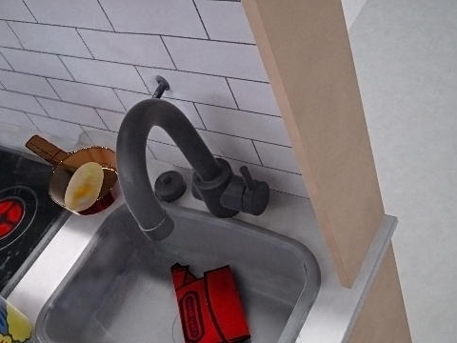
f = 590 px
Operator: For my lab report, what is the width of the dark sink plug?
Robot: 31 mm wide.
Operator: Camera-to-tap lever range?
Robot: The tap lever sits about 526 mm away.
